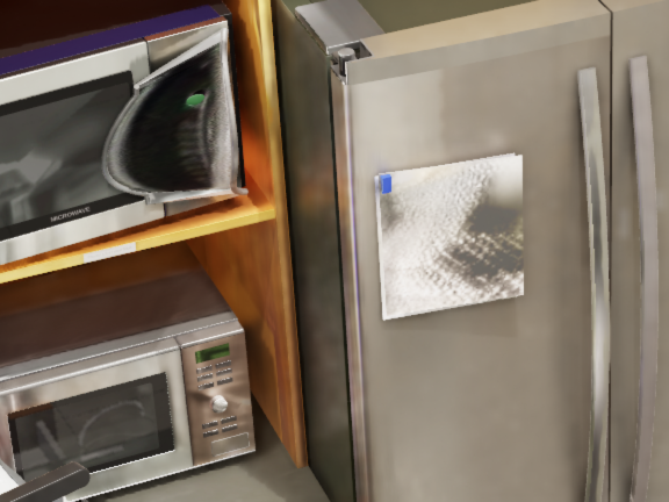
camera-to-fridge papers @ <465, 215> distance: 3.88 m
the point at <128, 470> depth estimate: 4.37 m
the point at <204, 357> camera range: 4.31 m
